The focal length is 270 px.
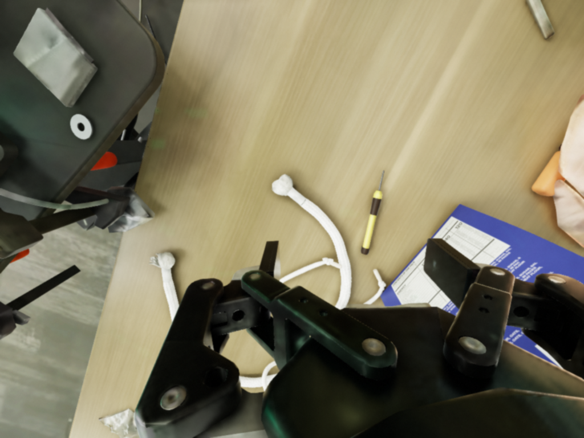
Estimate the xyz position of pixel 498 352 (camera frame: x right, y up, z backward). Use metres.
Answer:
(0.052, -0.034, -0.068)

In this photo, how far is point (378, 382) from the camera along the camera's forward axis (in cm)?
6.8

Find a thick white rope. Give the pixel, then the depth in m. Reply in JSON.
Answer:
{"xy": [287, 185], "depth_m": 0.316}

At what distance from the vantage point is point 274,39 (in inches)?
11.53

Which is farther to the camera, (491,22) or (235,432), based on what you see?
(491,22)

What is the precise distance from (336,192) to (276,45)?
178mm

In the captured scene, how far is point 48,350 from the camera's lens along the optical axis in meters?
1.169

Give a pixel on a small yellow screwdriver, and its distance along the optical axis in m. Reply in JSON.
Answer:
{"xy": [376, 194], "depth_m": 0.328}

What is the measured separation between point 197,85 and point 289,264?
0.803ft

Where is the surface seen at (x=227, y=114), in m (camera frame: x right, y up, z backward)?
(-0.075, 0.122, -0.314)

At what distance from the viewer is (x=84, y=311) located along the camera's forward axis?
111.4 centimetres

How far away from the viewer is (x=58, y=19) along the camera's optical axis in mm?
205

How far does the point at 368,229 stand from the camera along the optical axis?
342mm

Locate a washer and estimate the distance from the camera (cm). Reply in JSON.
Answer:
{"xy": [74, 119], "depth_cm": 22.3}

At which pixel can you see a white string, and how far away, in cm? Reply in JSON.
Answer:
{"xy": [333, 264], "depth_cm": 35.0}

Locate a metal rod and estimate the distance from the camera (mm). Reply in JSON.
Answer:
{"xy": [547, 28], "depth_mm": 284}

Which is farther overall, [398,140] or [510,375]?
[398,140]

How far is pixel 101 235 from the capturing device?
40.20 inches

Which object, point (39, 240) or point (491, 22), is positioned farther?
point (491, 22)

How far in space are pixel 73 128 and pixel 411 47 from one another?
33.9 cm

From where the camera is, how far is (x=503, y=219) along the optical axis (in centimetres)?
34.7

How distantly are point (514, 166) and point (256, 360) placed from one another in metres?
0.436
